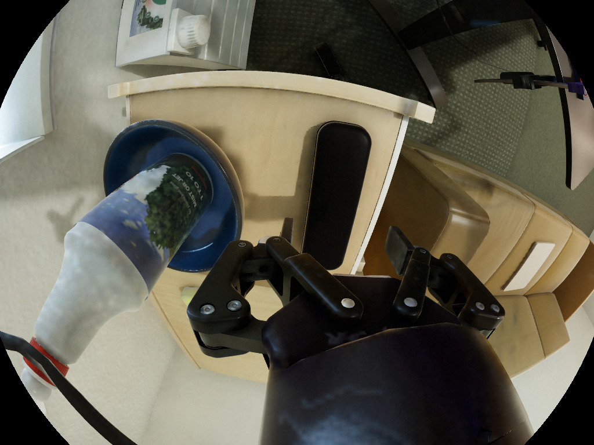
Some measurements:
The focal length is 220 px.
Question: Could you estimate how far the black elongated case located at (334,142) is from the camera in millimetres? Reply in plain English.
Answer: Somewhere near 196 mm.

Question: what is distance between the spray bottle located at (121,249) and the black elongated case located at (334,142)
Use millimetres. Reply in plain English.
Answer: Somewhere around 197 mm.

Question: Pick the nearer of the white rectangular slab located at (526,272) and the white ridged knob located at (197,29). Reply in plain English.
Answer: Looks like the white ridged knob.

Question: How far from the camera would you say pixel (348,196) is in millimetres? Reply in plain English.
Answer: 221 mm or so.

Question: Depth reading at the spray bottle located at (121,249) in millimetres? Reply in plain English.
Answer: It's about 111 mm away.

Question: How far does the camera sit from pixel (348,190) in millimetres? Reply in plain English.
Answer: Pixel (348,190) sits about 218 mm away.

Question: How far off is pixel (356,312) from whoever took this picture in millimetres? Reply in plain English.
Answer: Roughly 68 mm.

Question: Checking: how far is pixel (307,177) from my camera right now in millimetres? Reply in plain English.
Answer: Roughly 245 mm from the viewpoint.

